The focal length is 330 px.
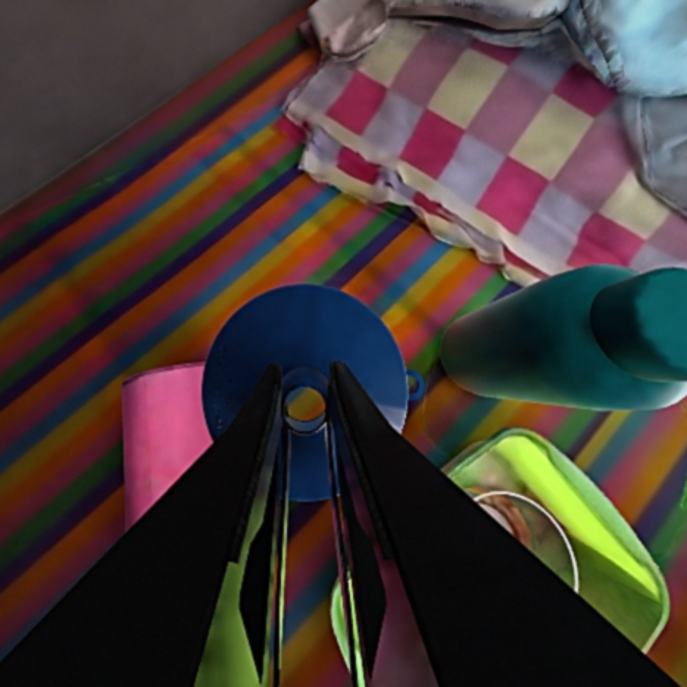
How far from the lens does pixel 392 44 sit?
41.2cm

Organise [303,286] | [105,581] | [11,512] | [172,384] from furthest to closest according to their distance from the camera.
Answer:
1. [11,512]
2. [172,384]
3. [303,286]
4. [105,581]

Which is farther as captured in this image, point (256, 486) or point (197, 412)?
point (197, 412)

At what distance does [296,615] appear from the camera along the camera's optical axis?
1.307 feet

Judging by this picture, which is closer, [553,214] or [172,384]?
[172,384]

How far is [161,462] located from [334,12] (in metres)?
0.616

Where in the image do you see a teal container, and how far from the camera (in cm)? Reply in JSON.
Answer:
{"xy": [530, 362], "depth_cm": 26.1}

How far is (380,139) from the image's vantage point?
1.410ft

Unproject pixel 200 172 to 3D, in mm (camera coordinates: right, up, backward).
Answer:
(-223, 266, -423)

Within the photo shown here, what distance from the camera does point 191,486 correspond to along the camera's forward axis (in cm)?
5.3

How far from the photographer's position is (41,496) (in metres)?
0.373

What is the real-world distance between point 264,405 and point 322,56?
0.597m

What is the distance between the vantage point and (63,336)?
0.384 metres

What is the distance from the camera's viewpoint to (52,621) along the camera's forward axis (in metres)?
0.036

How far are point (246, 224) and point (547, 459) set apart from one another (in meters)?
0.419

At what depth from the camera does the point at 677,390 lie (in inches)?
9.20

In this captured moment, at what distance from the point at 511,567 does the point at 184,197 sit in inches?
20.29

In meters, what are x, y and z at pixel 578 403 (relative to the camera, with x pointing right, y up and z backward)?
(0.149, -0.028, -0.261)
